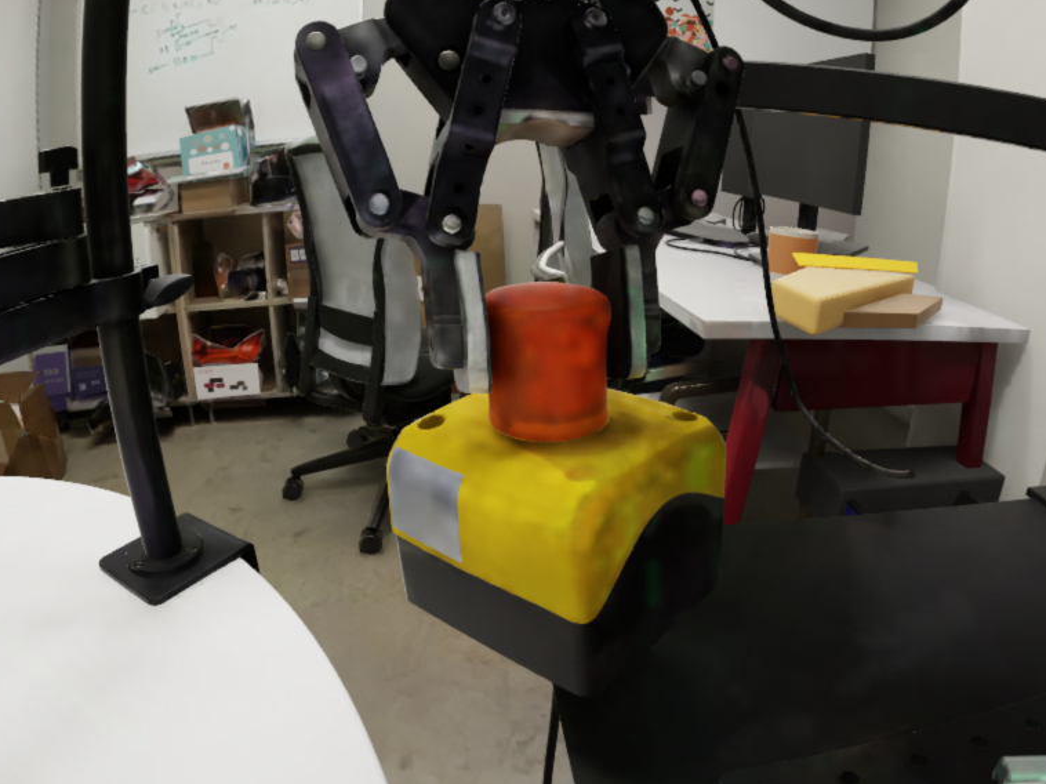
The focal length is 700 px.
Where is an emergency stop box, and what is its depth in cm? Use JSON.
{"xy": [595, 533], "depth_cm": 16.3}
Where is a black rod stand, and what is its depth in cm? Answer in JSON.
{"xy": [111, 113], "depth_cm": 27.8}
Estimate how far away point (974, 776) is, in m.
0.174
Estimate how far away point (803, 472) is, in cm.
133.8
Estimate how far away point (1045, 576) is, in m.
0.301
